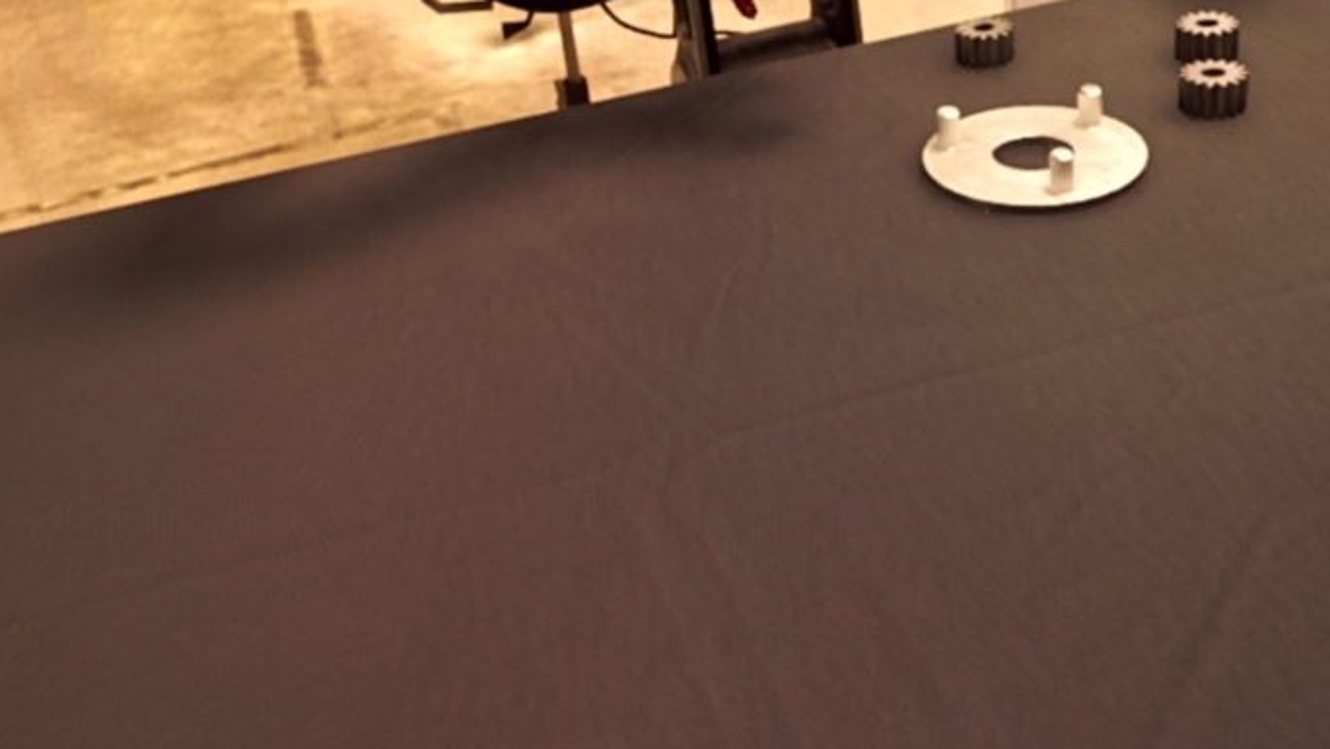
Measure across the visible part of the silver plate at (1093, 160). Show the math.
Physical span ≈ 13.9 cm
Opposite edges: (923, 172), (1141, 139)
Span in the image = √((1141 − 923)² + (172 − 139)²) = 220 px
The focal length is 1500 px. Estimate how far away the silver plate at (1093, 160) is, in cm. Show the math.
Depth = focal length × physical span / span in the image = 1500 × 13.9 / 220 = 94.8 cm
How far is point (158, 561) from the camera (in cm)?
72.3
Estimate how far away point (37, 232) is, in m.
1.071
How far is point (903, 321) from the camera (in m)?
0.818
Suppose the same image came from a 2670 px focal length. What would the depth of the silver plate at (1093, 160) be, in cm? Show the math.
Depth = focal length × physical span / span in the image = 2670 × 13.9 / 220 = 168.7 cm
